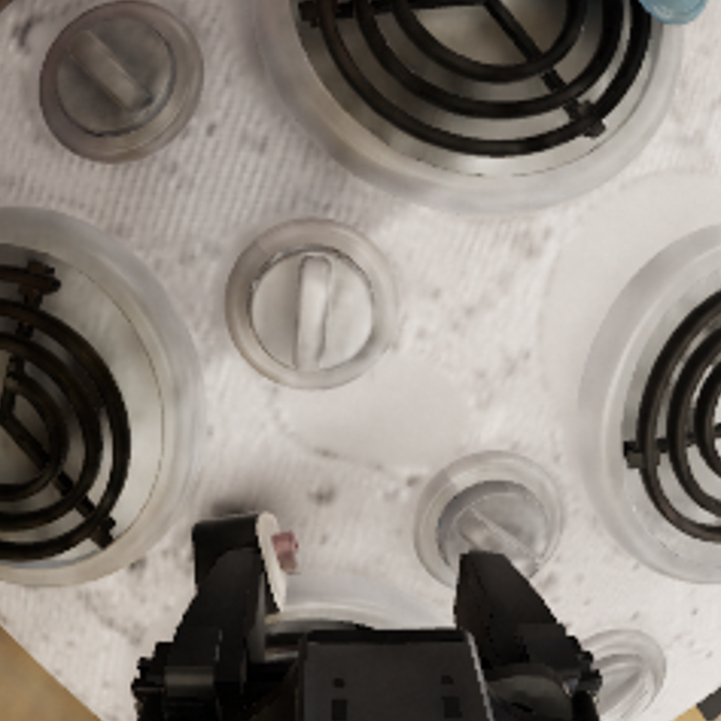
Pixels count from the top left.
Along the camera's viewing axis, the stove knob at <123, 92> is 7.0 in out.
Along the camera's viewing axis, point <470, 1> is 7.1 in out.
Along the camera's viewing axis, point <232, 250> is 8.1 in out.
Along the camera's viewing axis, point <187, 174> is 7.9 in out.
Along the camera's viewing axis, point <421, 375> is 8.5 in out.
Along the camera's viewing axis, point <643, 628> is 9.4 in out.
